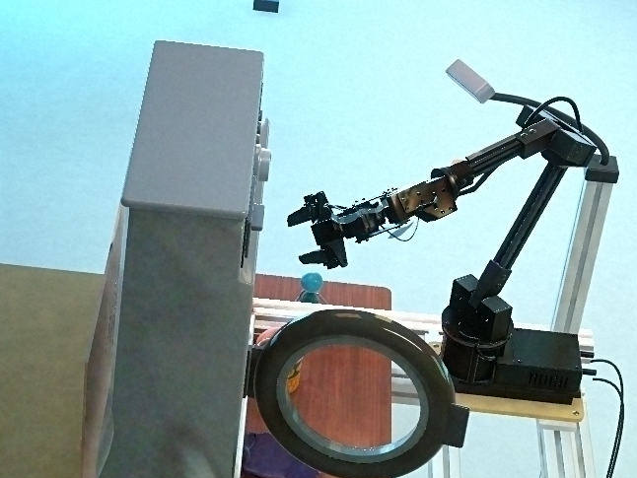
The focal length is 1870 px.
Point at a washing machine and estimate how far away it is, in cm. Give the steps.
Location: (167, 348)
Edges: (120, 266), (255, 279)
Apparent size = √((255 - 120)² + (279 - 266)²) = 136 px
True size ≈ 15.4 cm
Depth = focal length · true size / apparent size = 1870 · 15.4 / 136 = 211.8 cm
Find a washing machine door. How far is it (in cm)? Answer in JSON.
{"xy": [328, 401], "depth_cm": 228.1}
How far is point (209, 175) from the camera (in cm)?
213.6
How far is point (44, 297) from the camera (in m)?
2.970
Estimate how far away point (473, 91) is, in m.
2.555
